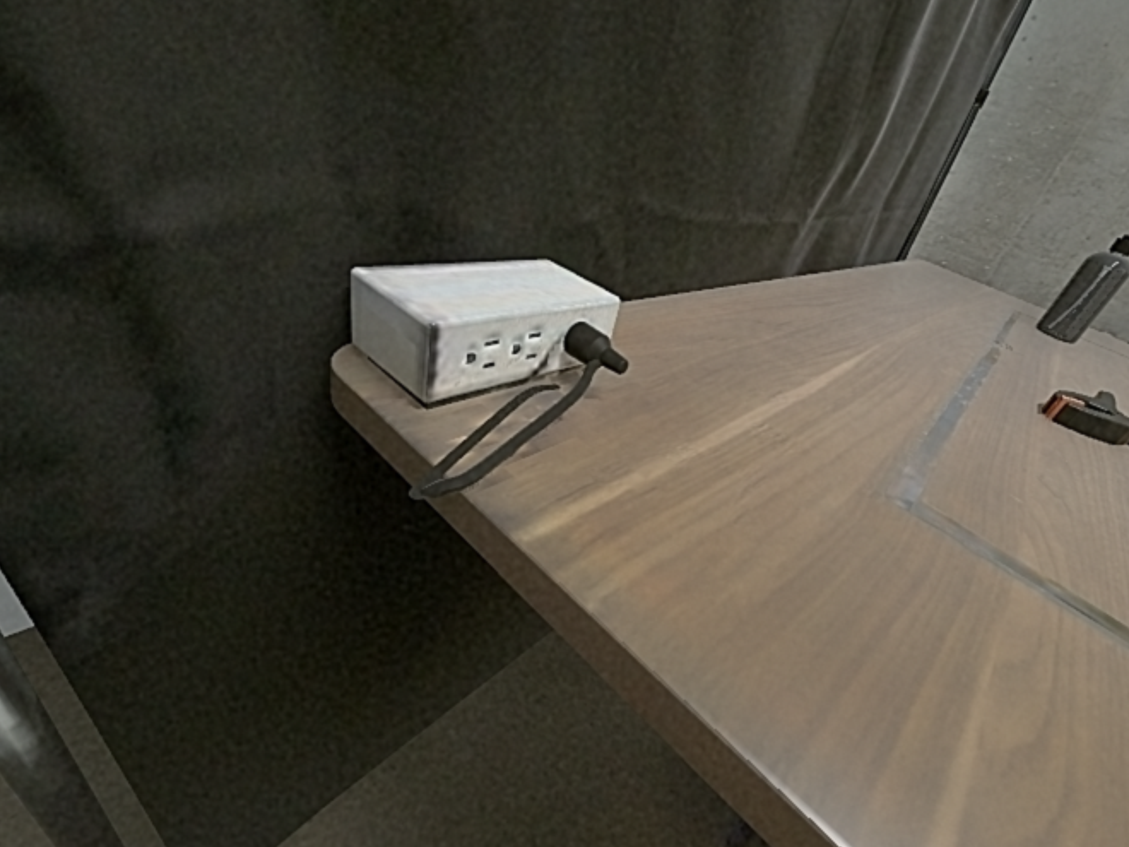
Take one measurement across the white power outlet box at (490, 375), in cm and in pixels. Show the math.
Actual span: about 12.5 cm
Edge pixels: (395, 382), (629, 366)
Apparent span = sqrt((629 - 395)^2 + (382 - 366)^2) = 235 px
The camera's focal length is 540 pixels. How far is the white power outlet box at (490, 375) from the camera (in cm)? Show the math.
Distance from the camera = focal length * actual span / apparent span = 540 * 12.5 / 235 = 28.7 cm
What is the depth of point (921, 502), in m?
0.338
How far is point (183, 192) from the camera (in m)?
0.200
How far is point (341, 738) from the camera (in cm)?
49.4
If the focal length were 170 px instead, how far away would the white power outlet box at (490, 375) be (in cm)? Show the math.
Distance from the camera = focal length * actual span / apparent span = 170 * 12.5 / 235 = 9.0 cm
